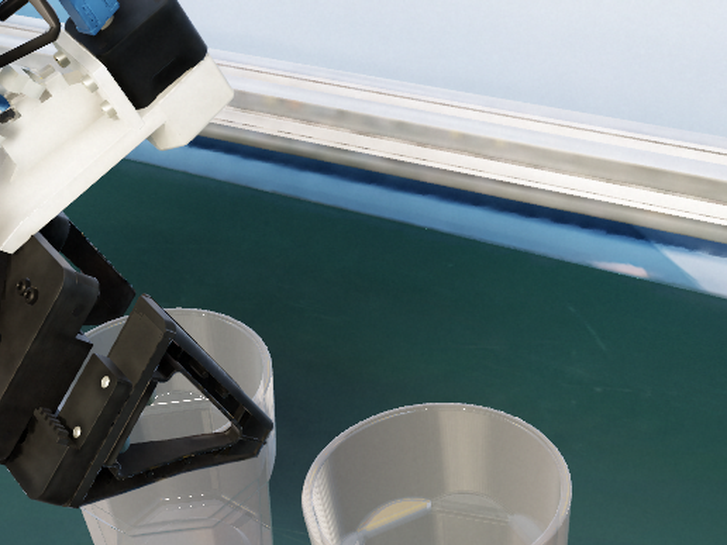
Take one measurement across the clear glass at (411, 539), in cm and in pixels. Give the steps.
Actual size ≈ 7.8 cm
Endpoints: (310, 539), (567, 539)
Size in the image = 567 − 310 = 257 px
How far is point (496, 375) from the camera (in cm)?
71.3
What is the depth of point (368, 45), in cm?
76.3
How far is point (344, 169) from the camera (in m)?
0.823
